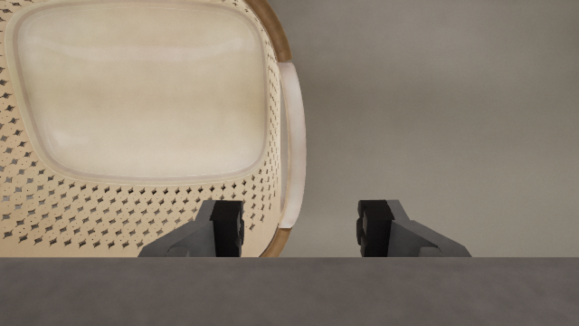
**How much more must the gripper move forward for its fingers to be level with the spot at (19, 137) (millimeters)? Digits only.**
226

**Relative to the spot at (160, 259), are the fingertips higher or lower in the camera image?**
higher

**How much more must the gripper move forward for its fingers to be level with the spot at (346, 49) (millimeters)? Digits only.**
250

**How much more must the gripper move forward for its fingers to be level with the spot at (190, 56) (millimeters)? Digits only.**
240

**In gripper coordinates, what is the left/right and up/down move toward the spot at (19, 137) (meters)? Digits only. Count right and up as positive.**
(-0.271, -0.047)

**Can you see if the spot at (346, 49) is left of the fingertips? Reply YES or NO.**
NO

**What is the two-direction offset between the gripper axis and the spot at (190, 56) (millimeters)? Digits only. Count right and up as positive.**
(-98, 28)

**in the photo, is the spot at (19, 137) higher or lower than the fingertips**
higher

